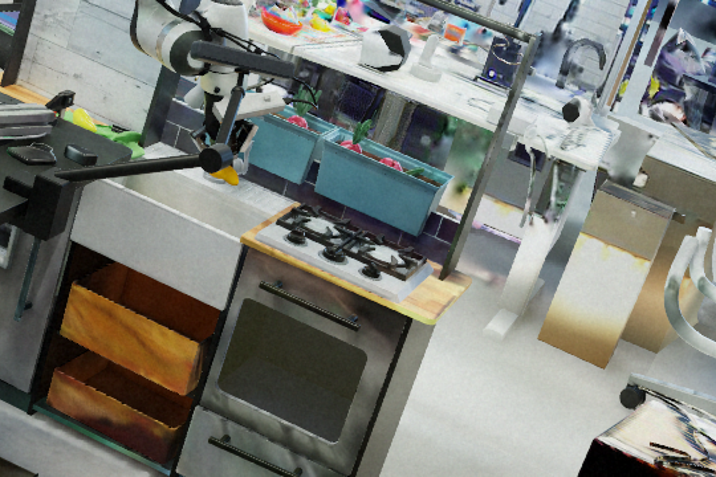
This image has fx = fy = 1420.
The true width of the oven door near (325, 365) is 33 cm.
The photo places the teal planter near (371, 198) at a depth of 284 cm.
